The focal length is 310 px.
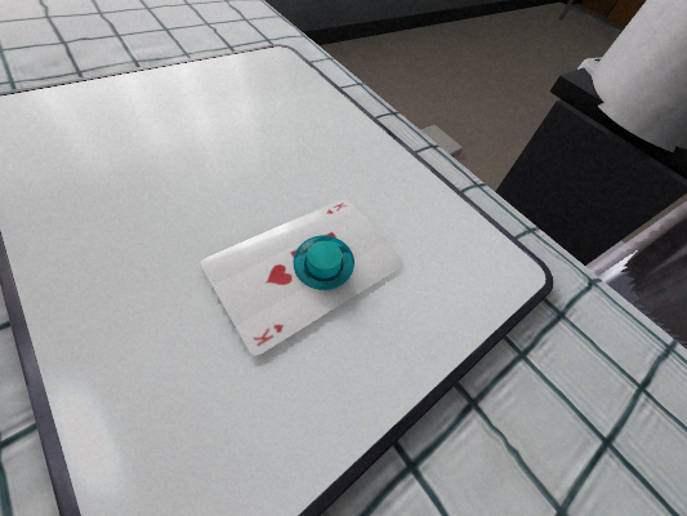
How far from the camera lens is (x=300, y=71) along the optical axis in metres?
0.261

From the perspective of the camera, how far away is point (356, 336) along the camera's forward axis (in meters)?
0.140

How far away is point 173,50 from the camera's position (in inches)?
10.74

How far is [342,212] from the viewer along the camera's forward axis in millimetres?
176

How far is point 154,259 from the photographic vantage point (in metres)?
0.154

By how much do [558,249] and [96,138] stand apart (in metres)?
0.293

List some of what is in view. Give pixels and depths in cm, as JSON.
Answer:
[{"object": "playing card", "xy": [281, 298], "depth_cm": 14.4}, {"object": "white dry erase board", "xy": [160, 418], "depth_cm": 11.8}]

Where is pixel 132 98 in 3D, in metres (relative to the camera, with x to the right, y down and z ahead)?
(-0.142, -0.108, 0.220)

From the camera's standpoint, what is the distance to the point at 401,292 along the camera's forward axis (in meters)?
0.154

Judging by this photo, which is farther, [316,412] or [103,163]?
[103,163]

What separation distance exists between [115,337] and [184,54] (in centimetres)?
25.0

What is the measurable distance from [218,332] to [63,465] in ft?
0.197

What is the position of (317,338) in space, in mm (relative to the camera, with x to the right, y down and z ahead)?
(-10, 36, 138)

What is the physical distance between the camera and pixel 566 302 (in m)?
0.165

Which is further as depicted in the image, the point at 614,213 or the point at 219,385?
the point at 614,213

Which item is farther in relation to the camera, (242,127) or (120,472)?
(242,127)

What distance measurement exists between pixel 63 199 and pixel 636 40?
44.2cm

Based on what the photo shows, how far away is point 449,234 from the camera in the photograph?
0.177 meters
